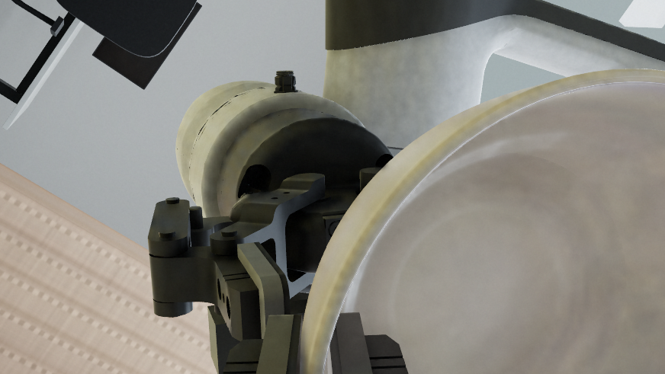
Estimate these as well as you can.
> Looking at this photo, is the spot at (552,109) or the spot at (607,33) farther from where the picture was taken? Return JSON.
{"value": "spot at (607,33)"}
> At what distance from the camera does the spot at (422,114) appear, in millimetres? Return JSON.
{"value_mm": 427}
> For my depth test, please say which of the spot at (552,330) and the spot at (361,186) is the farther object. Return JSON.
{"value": "spot at (361,186)"}
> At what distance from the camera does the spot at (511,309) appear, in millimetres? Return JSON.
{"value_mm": 194}
